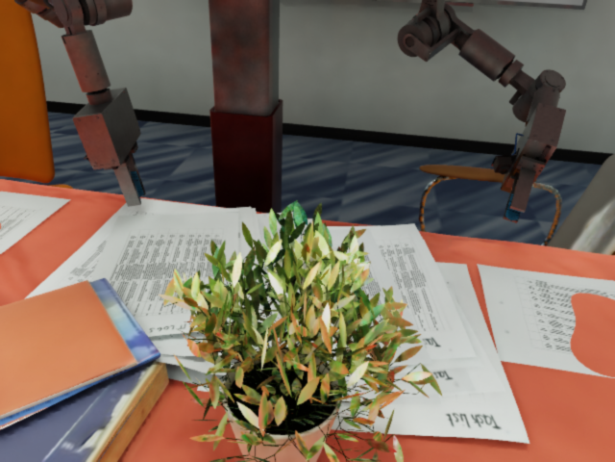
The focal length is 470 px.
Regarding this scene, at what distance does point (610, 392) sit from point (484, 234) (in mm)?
1805

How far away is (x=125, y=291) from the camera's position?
2.232ft

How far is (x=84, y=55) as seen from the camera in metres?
0.690

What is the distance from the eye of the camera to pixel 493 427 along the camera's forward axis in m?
0.510

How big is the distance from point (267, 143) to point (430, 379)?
72.7 cm

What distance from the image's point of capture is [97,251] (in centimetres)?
76.8

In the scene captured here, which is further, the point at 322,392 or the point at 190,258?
the point at 190,258

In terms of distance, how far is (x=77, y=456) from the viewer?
43.3cm

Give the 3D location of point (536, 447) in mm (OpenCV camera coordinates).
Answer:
(244, 230, 506)

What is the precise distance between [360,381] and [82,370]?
0.309 m

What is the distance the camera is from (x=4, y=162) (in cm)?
155.8

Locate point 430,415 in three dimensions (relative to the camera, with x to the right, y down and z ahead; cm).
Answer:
(13.7, 20.4, 52.7)

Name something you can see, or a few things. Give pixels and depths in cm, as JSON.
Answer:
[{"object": "white sheet", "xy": [88, 252], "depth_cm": 76.4}, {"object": "green plant", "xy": [266, 403], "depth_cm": 31.8}, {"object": "orange book", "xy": [53, 328], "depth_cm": 55.6}]

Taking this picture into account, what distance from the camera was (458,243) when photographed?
0.846 meters

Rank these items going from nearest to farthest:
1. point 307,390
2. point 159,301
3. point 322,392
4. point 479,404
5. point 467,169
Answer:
point 307,390
point 322,392
point 479,404
point 159,301
point 467,169

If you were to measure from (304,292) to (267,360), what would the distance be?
0.064m

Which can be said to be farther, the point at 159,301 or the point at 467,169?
the point at 467,169

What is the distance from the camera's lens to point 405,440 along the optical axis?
506mm
